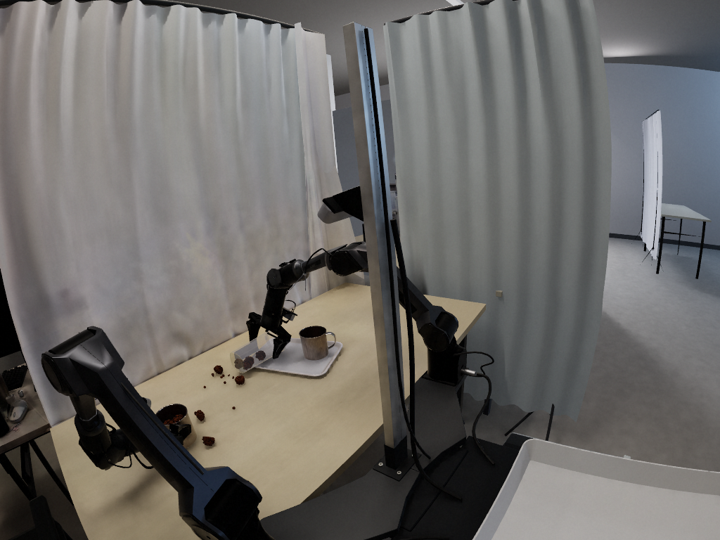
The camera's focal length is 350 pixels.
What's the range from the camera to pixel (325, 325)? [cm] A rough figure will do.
127 centimetres
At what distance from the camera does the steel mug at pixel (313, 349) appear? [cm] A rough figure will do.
102 centimetres
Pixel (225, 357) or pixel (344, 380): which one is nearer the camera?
Pixel (344, 380)
